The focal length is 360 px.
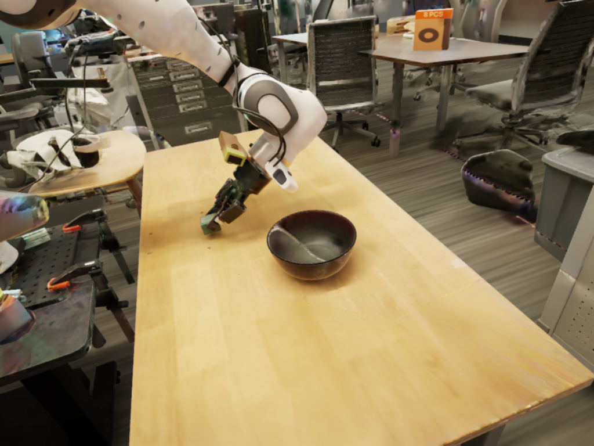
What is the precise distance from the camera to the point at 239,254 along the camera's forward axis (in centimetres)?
76.5

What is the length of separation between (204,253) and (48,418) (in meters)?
0.835

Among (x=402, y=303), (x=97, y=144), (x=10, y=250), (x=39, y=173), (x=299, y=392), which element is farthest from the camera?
(x=97, y=144)

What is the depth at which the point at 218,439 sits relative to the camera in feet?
1.501

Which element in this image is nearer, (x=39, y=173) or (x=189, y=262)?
(x=189, y=262)

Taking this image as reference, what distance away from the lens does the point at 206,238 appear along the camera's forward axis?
2.711ft

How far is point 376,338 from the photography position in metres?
0.560

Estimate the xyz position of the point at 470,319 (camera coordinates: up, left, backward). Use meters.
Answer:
(-0.151, -0.271, -0.571)

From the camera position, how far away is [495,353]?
1.703ft

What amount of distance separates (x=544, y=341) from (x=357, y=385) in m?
0.282

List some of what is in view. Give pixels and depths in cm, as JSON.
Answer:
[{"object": "black bowl", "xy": [317, 247], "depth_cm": 75.1}]

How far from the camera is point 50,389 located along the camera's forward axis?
93.7 cm

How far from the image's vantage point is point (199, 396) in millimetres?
508

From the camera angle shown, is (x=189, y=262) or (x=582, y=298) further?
(x=582, y=298)

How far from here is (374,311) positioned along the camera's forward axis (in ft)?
1.981

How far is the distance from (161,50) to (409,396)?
2.143 feet

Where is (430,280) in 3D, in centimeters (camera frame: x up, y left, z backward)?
(-10.3, -23.8, -64.9)

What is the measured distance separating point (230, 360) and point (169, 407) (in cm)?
10.1
